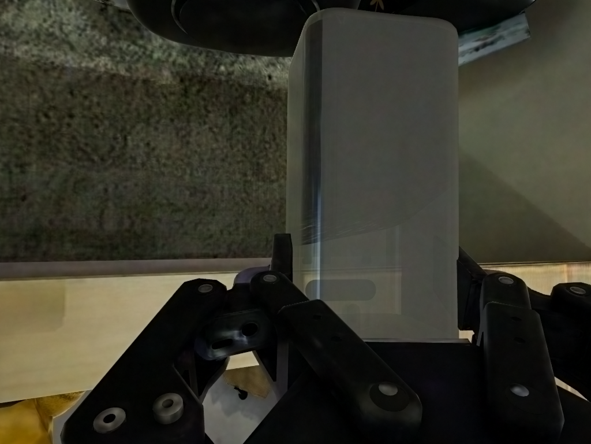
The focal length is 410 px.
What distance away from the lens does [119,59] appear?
516 mm

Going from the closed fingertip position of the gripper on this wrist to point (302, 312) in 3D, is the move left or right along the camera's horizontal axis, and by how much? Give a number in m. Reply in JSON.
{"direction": "left", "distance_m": 0.026}

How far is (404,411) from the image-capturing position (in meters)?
0.069

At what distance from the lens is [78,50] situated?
49.5cm

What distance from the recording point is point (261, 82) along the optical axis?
604mm

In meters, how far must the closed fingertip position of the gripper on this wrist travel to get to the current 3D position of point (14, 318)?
0.196

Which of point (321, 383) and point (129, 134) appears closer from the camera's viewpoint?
point (321, 383)

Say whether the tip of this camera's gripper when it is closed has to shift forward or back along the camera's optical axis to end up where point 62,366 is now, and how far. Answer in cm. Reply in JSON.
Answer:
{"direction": "forward", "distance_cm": 6.3}

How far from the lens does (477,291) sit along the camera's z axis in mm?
131

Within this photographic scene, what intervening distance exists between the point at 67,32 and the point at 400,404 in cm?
57.4

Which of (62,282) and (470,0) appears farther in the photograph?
(470,0)

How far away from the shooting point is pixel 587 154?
49.8cm

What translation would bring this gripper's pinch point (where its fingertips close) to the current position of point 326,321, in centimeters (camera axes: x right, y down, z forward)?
(-2.0, 1.1, -8.0)

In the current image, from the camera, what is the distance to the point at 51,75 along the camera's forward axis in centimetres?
48.1

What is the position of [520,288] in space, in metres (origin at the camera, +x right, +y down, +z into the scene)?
(0.066, 0.019, 0.118)

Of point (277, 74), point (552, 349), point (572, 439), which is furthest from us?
point (277, 74)

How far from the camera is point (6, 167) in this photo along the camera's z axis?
1.498 ft

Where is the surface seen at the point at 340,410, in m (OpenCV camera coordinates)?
(0.009, 0.036, 0.078)

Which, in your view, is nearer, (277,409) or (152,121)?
(277,409)

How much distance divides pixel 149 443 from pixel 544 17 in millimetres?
679

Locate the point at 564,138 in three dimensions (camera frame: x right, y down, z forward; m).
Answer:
(0.346, -0.107, 0.524)

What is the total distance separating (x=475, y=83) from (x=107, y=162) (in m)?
0.557

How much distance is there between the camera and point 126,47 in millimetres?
520

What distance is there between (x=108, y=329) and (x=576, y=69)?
596 mm

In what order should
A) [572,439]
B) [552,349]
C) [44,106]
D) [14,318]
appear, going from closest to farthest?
[572,439] < [552,349] < [14,318] < [44,106]

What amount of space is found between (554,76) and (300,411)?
614mm

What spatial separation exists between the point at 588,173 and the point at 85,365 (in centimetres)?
56.5
